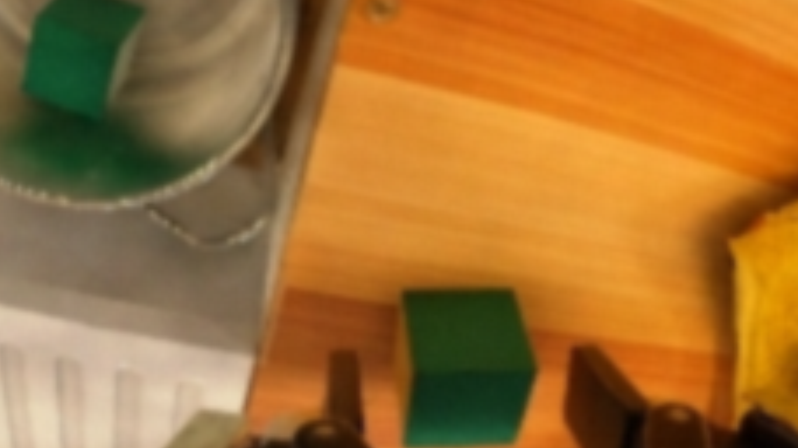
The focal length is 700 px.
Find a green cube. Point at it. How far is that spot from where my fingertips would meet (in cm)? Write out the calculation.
Where the fingertips would meet: pixel (463, 373), depth ≈ 17.1 cm
Green cube: pixel (456, 362), depth ≈ 15.5 cm
Forward = object depth - fingertip depth = 15.5 - 17.1 = -1.6 cm
Right of the fingertips ≈ -0.4 cm
Down from the fingertips ≈ -0.6 cm
Distance = √(forward² + right² + down²) = √((-1.6)² + (-0.4)² + (-0.6)²) = 1.8 cm
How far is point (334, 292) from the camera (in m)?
0.175
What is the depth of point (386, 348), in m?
0.188
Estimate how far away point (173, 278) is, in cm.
21.5
